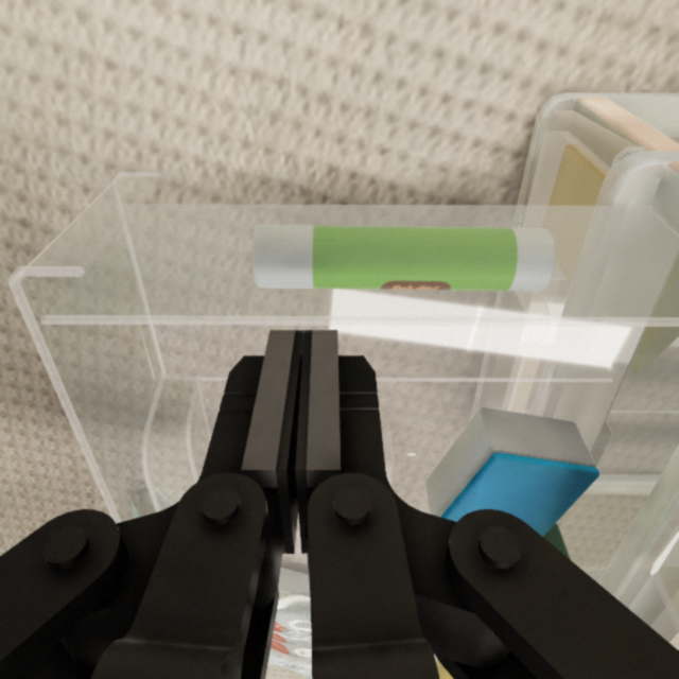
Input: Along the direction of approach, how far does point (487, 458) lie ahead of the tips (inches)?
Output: ~1 in
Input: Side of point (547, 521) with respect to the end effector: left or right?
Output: Right
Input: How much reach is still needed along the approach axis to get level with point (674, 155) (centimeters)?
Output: ~5 cm
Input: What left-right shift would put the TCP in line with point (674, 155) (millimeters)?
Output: Right by 88 mm
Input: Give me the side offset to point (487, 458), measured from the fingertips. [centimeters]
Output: Right by 5 cm
